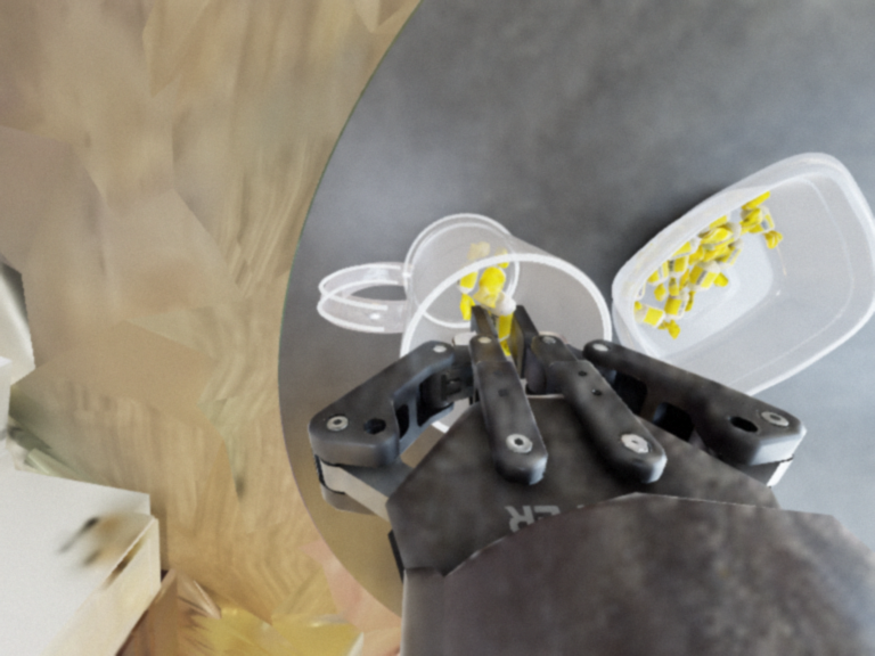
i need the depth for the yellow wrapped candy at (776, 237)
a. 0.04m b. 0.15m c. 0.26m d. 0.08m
c
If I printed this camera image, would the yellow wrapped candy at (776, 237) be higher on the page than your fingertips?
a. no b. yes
b
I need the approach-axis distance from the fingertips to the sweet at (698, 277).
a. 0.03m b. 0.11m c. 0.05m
b
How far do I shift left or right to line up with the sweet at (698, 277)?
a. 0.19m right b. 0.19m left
a
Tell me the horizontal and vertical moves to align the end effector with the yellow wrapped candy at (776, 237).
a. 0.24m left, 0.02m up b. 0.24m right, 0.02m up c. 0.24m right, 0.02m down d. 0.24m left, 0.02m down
b
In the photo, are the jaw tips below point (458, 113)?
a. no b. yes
b
